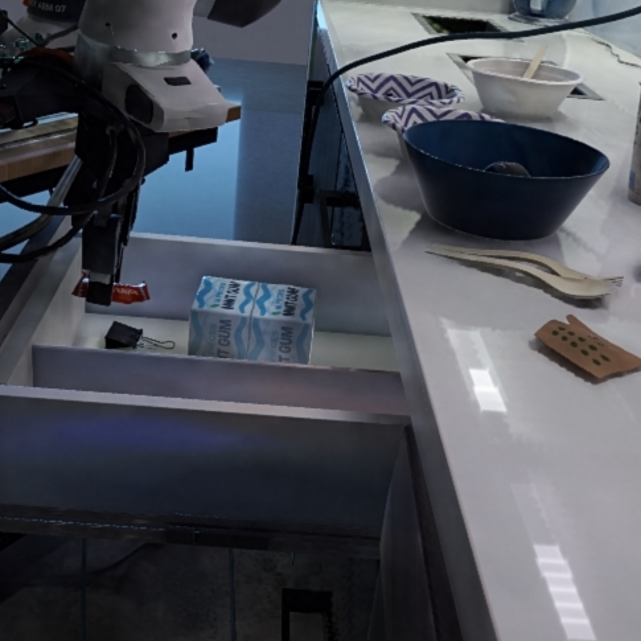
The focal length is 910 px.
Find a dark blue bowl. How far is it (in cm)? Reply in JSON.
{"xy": [442, 164], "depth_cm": 73.4}
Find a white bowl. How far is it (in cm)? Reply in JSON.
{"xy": [553, 83], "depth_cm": 112.6}
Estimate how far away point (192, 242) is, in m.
0.876
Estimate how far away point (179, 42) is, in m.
0.676
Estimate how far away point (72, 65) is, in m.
0.726
